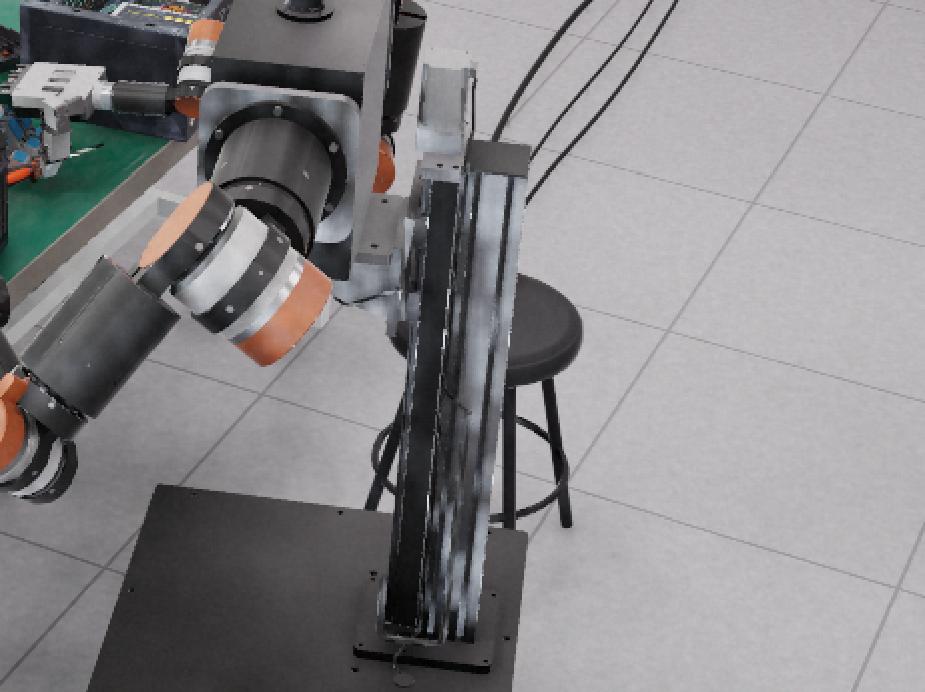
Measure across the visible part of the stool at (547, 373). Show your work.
Physical size ≈ 37.2 cm
Endpoints: (531, 515), (557, 288)
Apparent size = √((557 - 531)² + (515 - 288)²) = 228 px
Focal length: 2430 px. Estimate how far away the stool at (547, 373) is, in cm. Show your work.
Depth = focal length · physical size / apparent size = 2430 · 37.2 / 228 = 396.5 cm
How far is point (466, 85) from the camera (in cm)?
291.9
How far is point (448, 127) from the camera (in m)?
2.94
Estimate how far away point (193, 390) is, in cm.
452.3
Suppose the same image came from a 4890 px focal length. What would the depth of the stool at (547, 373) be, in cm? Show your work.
Depth = focal length · physical size / apparent size = 4890 · 37.2 / 228 = 797.8 cm
